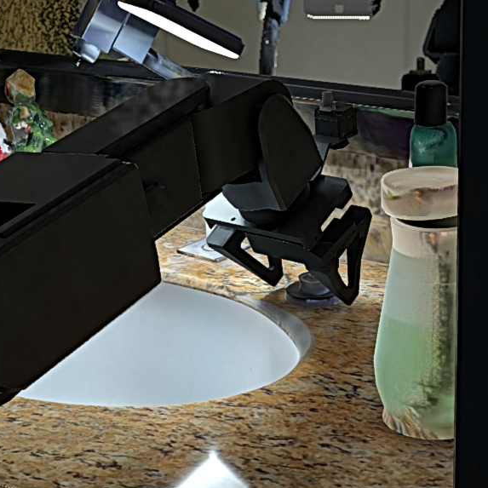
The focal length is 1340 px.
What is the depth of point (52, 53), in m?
1.306
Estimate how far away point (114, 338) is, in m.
1.202
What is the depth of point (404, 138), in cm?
107.3
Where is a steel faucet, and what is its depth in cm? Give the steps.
Location: (108, 19)
Opposite edges: (78, 18), (115, 37)
Size in the image = sqrt((115 - 78)**2 + (37 - 18)**2) = 42 px
Real size ~ 3.5 cm
Depth = focal length * real size / size in the image = 1340 * 3.5 / 42 = 111.7 cm
